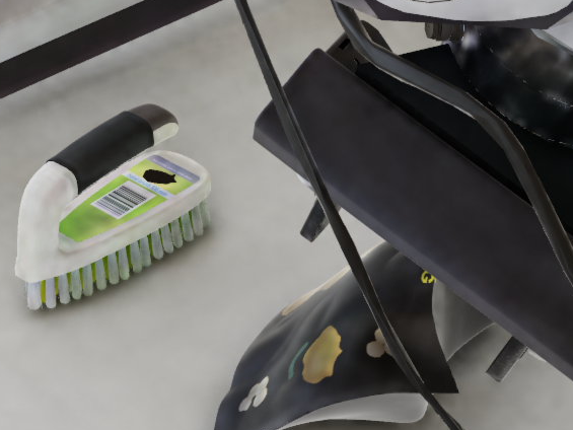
Of pixel (x=453, y=101) and pixel (x=329, y=234), the one farther from the camera is pixel (x=329, y=234).
Out of pixel (x=18, y=409) and pixel (x=564, y=329), the one further from the camera is pixel (x=18, y=409).
Along the camera's viewing axis, pixel (x=152, y=76) is 119.4 centimetres out.
